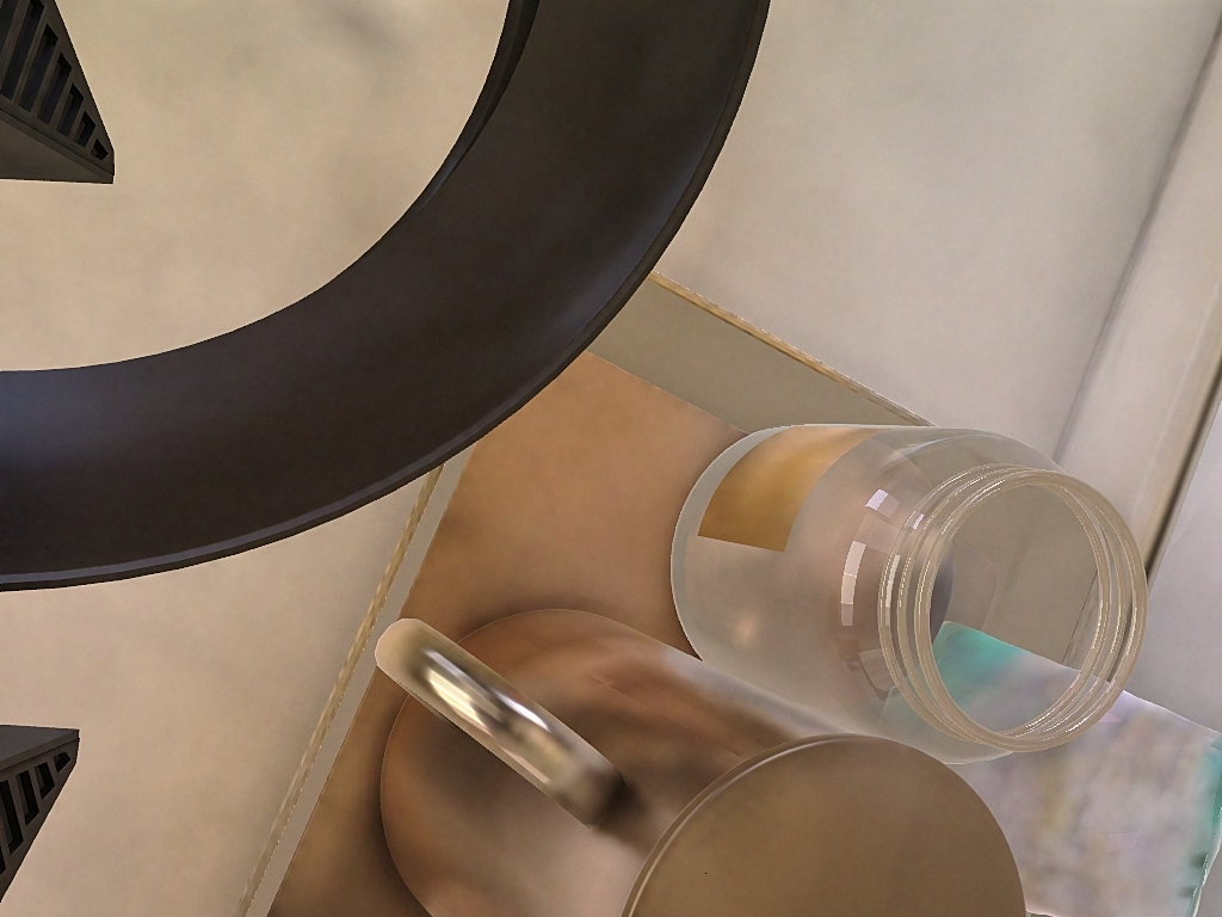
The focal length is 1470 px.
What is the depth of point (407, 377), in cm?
22.9
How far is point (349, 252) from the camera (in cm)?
46.5
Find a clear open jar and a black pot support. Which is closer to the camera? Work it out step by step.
Clear open jar: at (818, 579), depth ≈ 41.5 cm
Black pot support: at (580, 149), depth ≈ 24.5 cm
Depths: 24.5 < 41.5
Closer: black pot support
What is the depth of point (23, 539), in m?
0.20
